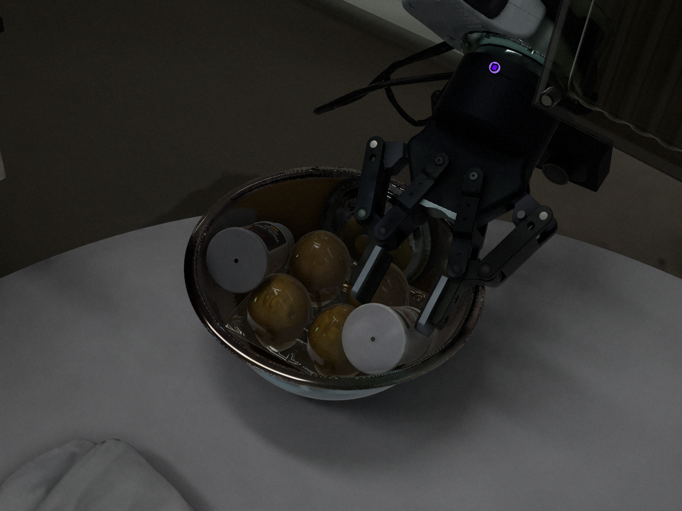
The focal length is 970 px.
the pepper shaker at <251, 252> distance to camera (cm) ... 63.5
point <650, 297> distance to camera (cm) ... 76.1
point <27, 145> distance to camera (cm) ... 188.5
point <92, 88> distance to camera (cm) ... 202.3
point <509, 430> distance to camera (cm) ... 66.1
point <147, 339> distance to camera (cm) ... 68.5
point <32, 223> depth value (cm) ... 174.5
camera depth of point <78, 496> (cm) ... 55.4
